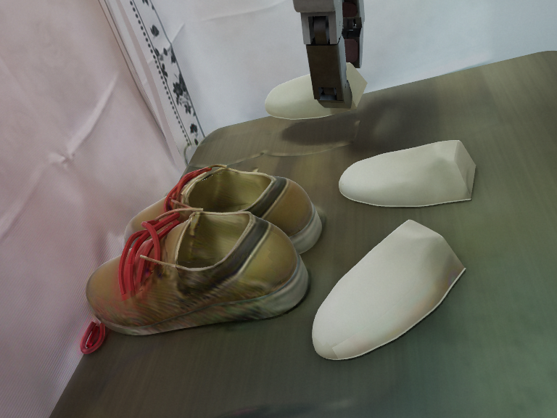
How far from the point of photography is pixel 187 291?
44.3cm

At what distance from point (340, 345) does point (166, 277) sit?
0.581 ft

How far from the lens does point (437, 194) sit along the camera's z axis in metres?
0.491

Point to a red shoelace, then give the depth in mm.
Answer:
[122,292], 443 mm

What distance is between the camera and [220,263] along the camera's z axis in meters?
0.417

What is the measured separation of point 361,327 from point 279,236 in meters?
0.113

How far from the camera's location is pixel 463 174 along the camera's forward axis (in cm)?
47.8

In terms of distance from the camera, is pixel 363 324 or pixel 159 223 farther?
pixel 159 223

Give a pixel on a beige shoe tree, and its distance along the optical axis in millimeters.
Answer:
[389, 291], 387 millimeters

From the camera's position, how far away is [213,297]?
0.443 meters

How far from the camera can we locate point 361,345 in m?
0.387

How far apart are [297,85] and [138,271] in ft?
1.125

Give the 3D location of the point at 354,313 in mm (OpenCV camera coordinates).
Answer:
(63, 88, 388)

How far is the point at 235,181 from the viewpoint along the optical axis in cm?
56.4

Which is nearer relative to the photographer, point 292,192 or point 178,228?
point 178,228

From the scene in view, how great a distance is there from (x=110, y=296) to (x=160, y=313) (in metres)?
0.062

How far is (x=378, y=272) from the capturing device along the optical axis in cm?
39.8

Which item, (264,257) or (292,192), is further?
(292,192)

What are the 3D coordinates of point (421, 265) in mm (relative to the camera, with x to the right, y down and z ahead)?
(119, 47, 391)
